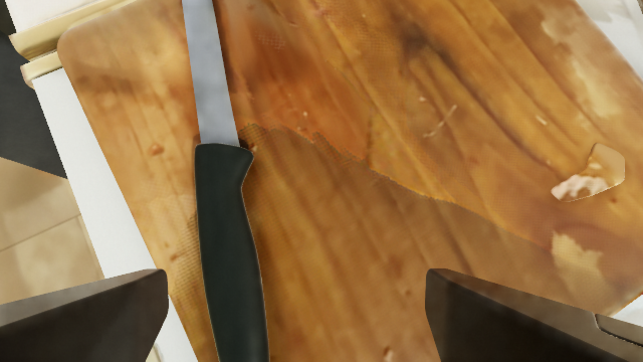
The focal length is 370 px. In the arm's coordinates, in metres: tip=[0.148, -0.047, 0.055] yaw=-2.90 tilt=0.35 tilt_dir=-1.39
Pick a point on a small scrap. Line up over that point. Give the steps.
Small scrap: at (586, 183)
Spot straight below the gripper: (306, 274)
Gap right in the picture ≈ 0.157 m
Gap up in the picture ≈ 0.050 m
Picture right, in the arm's axes = (cos(yaw), sin(yaw)) = (cos(-2.90), sin(-2.90)) = (-0.971, -0.239)
Picture up, in the arm's axes = (-sin(yaw), cos(yaw)) = (0.239, -0.971)
Move = gap right × picture right + gap up × picture up = 0.157 × (-0.971, -0.239) + 0.050 × (0.239, -0.971) = (-0.140, -0.086) m
Goal = tip + move = (0.148, -0.047) + (-0.140, -0.086) = (0.008, -0.133) m
Length of the move = √((-0.140)² + (-0.086)²) = 0.164 m
Already lined up (within 0.02 m)? 0.164 ≥ 0.02, so no
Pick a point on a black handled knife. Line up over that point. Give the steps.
Black handled knife: at (220, 235)
Spot straight below the gripper: (306, 274)
Gap right in the picture ≈ -0.043 m
Gap up in the picture ≈ 0.020 m
Picture right, in the arm's axes = (cos(yaw), sin(yaw)) = (cos(-2.90), sin(-2.90)) = (-0.971, -0.239)
Picture up, in the arm's axes = (-sin(yaw), cos(yaw)) = (0.239, -0.971)
Move = gap right × picture right + gap up × picture up = -0.043 × (-0.971, -0.239) + 0.020 × (0.239, -0.971) = (0.047, -0.009) m
Goal = tip + move = (0.148, -0.047) + (0.047, -0.009) = (0.195, -0.056) m
Length of the move = √(0.047² + (-0.009)²) = 0.048 m
Already lined up (within 0.02 m)? 0.048 ≥ 0.02, so no
